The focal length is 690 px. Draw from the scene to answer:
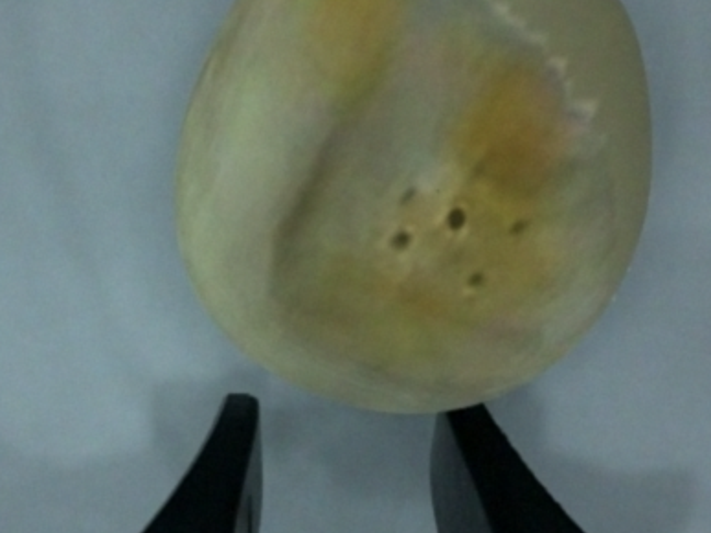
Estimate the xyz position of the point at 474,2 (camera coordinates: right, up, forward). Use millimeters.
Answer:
(13, 30, 83)

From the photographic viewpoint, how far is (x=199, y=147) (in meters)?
0.092

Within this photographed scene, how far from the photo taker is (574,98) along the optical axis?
8.8 cm

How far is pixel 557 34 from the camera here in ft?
0.283

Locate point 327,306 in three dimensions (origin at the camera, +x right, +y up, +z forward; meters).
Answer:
(-0.004, -0.005, 0.093)

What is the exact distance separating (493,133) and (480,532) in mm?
57

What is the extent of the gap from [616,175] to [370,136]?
3.2cm

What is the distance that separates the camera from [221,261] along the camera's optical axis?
9.4 centimetres

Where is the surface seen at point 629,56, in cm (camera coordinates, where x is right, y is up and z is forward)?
(3.4, 2.6, 9.3)

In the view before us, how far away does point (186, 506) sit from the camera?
9.5 centimetres

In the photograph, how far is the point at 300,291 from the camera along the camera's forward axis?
0.092 m

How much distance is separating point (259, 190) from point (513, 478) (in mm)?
57

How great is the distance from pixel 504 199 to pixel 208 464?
5.9cm

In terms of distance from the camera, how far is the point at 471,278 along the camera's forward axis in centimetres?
9.3

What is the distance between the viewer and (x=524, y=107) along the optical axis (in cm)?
8.6

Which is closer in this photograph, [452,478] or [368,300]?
[368,300]

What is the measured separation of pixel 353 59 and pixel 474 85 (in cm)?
1.5

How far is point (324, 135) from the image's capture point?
83 mm

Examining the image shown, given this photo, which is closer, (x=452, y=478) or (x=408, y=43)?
(x=408, y=43)

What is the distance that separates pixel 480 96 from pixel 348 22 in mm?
18
